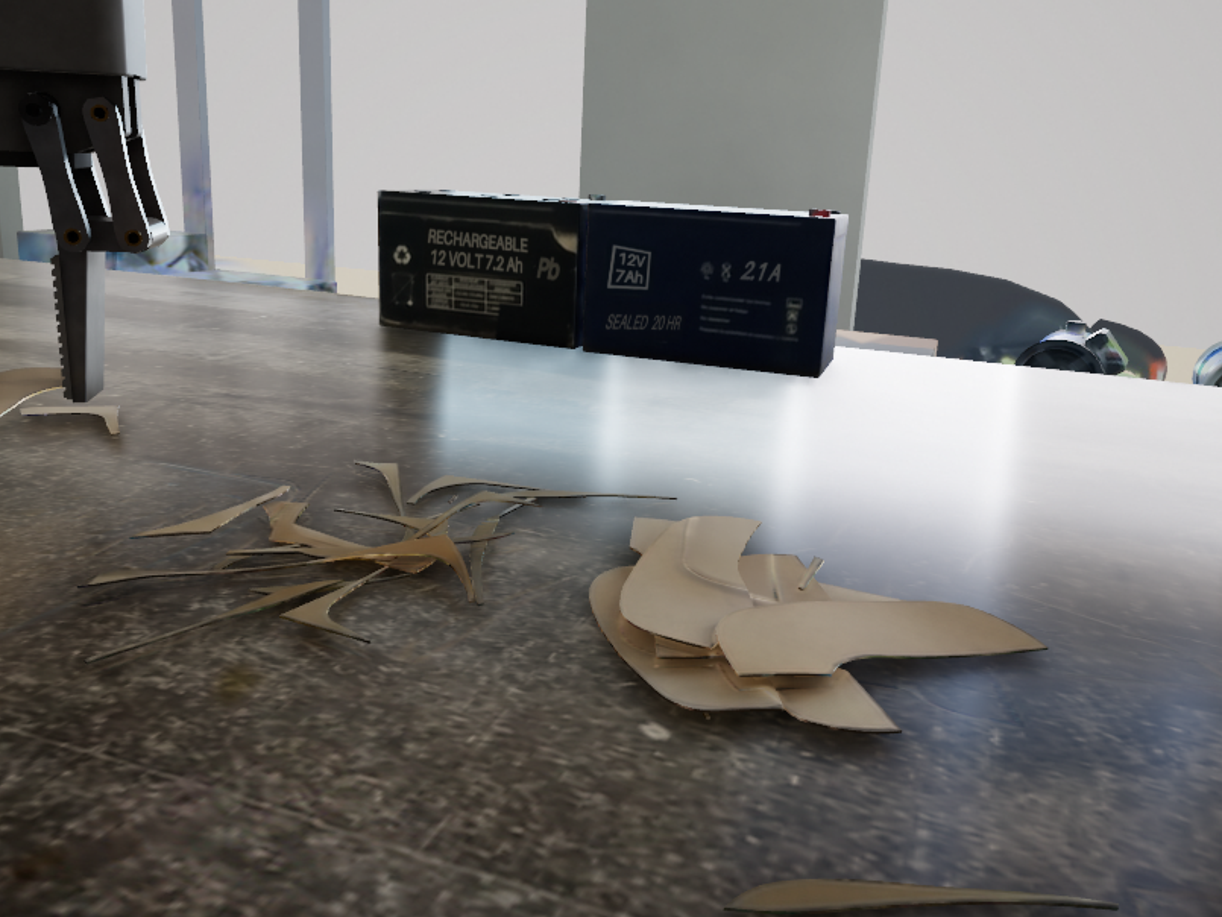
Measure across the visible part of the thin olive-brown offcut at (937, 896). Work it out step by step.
Physical size ≈ 5.9 cm
Endpoints: (737, 896), (1068, 896)
Apparent size = 1068 − 737 = 331 px
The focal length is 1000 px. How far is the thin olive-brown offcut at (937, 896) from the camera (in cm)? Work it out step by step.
Distance = focal length × physical size ÷ apparent size = 1000 × 5.9 ÷ 331 = 17.8 cm
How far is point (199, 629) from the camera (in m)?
0.262
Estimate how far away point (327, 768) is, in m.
0.205
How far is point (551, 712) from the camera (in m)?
0.230
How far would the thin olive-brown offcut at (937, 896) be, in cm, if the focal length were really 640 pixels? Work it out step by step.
Distance = focal length × physical size ÷ apparent size = 640 × 5.9 ÷ 331 = 11.4 cm
